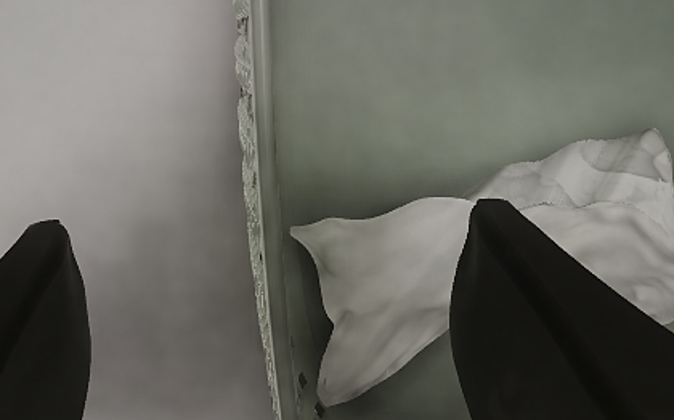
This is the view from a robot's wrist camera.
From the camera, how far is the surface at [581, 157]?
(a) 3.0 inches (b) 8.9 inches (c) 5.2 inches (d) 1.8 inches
(b)
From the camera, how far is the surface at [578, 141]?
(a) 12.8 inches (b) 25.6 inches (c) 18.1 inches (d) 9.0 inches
(d)
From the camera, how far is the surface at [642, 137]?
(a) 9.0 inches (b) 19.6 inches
(a)
